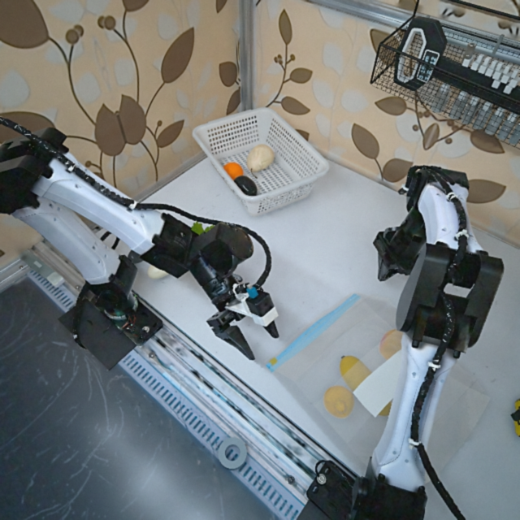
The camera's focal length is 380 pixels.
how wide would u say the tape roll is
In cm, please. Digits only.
5
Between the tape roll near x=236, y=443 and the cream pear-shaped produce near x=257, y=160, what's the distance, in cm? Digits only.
73
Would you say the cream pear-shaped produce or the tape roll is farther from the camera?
cream pear-shaped produce
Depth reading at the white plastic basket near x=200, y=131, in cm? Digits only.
108
